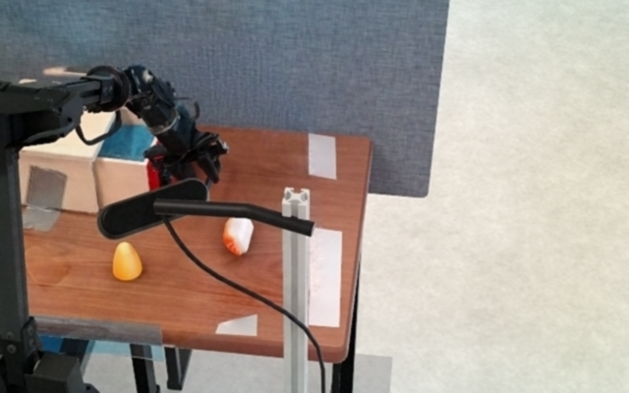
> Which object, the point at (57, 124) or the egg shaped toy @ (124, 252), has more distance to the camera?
the egg shaped toy @ (124, 252)
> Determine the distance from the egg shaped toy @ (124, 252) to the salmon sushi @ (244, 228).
0.15 m
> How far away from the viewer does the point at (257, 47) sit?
1.44 m
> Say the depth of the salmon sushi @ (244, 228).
1.33 m
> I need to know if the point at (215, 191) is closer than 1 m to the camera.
no
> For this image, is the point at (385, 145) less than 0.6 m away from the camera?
no
